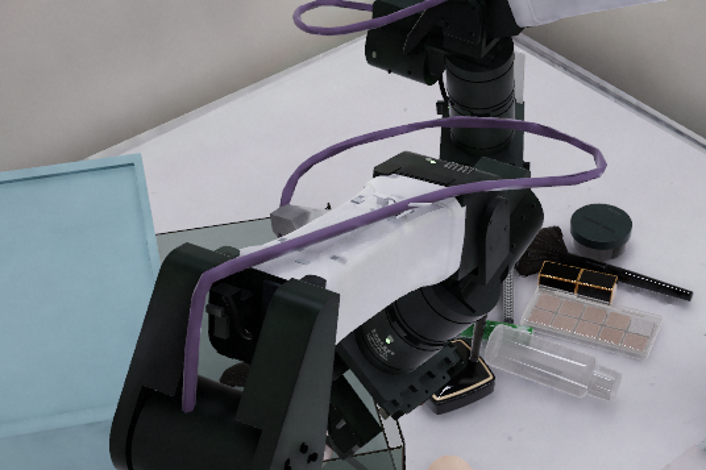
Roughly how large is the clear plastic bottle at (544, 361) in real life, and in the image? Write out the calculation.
True size ≈ 10.0 cm
Edges: (487, 341), (589, 378)
Apparent size = √((589 - 487)² + (378 - 341)²) = 109 px
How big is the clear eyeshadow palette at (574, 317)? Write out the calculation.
True size ≈ 12.6 cm
Edges: (527, 305), (655, 339)
Apparent size = √((655 - 527)² + (339 - 305)²) = 132 px
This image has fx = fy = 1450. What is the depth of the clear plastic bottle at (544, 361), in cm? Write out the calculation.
Depth = focal length × true size / apparent size = 1450 × 10.0 / 109 = 133.0 cm
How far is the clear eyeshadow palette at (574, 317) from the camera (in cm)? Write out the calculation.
Depth = focal length × true size / apparent size = 1450 × 12.6 / 132 = 138.4 cm
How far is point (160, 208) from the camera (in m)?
1.505
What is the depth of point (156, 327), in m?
0.718
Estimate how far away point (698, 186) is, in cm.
153.9
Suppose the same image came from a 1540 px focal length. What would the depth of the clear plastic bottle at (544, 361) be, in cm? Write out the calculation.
Depth = focal length × true size / apparent size = 1540 × 10.0 / 109 = 141.3 cm
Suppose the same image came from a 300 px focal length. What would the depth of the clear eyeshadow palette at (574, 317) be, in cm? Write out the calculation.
Depth = focal length × true size / apparent size = 300 × 12.6 / 132 = 28.6 cm
